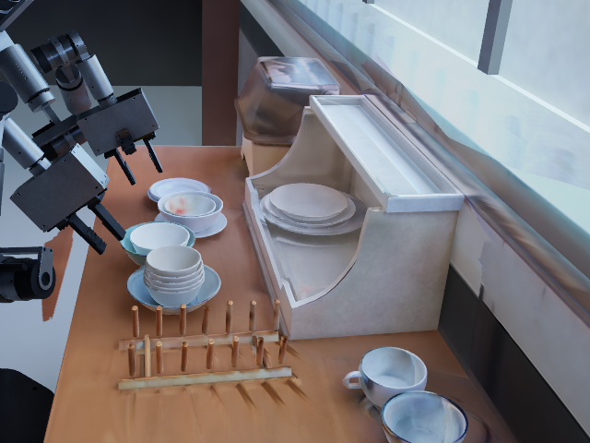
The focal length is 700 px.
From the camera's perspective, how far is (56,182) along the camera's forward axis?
1171 millimetres

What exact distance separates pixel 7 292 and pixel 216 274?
401 mm

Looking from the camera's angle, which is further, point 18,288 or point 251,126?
point 251,126

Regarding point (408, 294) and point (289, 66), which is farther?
point (289, 66)

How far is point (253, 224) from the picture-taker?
5.213 feet

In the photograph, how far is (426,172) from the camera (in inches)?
49.95

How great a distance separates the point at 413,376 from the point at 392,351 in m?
0.051

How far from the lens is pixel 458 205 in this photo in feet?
3.789

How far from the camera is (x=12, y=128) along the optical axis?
1138 millimetres

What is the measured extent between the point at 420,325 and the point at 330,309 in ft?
0.588

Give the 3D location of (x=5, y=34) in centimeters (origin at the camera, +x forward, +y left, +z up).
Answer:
(154.6, 64.3, 41.4)

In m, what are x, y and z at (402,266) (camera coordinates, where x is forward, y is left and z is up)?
(1.195, -0.184, -0.077)

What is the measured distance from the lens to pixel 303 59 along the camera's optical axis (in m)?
1.908

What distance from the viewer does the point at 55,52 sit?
130.5 centimetres

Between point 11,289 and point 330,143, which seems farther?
point 330,143

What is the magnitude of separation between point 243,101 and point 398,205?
85.3cm

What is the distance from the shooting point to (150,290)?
1232mm
